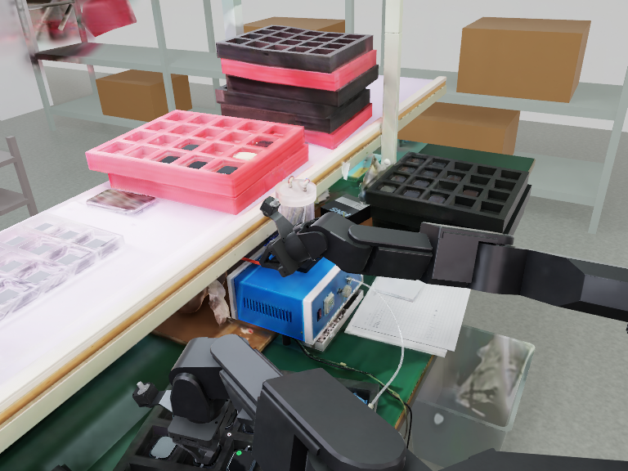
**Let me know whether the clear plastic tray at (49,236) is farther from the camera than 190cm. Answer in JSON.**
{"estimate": false}

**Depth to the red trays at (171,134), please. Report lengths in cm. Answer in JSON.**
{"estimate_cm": 127.0}

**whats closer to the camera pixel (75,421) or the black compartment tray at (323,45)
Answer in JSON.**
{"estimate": "pixel (75,421)"}

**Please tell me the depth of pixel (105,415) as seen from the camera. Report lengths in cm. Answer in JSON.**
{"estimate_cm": 95.1}

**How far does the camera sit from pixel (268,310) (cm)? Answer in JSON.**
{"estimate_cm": 106.4}

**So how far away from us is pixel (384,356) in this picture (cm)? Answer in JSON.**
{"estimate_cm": 106.2}

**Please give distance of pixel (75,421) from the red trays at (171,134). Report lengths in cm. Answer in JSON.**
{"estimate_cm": 65.1}

